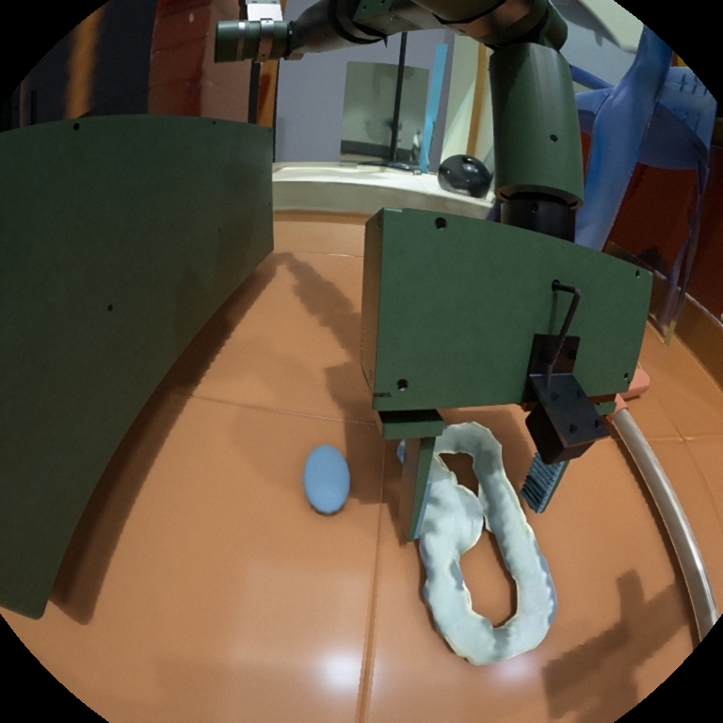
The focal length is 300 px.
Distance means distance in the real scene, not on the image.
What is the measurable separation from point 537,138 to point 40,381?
245 millimetres

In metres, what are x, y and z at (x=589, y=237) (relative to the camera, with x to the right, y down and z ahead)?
(0.375, -0.203, 0.371)

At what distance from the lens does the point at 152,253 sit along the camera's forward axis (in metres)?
0.17

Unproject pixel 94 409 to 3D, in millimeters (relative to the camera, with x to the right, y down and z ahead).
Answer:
(-155, 28, 127)

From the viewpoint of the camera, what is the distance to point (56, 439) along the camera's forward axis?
0.10 m

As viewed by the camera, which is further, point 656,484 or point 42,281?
point 656,484

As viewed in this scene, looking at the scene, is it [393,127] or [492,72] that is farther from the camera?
[393,127]

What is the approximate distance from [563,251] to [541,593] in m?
0.18

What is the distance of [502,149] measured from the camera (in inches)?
3.90

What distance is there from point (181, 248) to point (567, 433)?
0.885 ft

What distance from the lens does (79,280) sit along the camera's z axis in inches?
4.19

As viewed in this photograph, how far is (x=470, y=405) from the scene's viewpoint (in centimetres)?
11.3

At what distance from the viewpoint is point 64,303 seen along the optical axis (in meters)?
0.10

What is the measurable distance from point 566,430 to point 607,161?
474 millimetres

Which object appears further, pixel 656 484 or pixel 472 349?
pixel 656 484

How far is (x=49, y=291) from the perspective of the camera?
0.285 feet

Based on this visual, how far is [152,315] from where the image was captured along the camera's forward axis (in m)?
0.18
